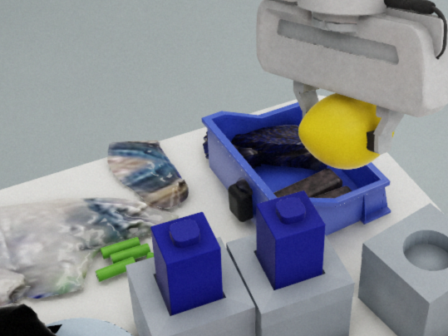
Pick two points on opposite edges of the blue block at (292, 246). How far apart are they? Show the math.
True span ≈ 8.1 cm
Endpoints: (278, 197), (302, 280)
Span in pixels = √((302 - 278)² + (280 - 197)²) = 86 px
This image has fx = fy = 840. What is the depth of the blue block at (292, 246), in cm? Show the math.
Depth = focal length × true span / span in pixels = 840 × 8.1 / 86 = 79.1 cm
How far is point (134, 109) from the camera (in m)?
2.232
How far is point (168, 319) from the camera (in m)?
0.728
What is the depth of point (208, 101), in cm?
227.3
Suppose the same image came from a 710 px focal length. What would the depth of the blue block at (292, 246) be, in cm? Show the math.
Depth = focal length × true span / span in pixels = 710 × 8.1 / 86 = 66.9 cm
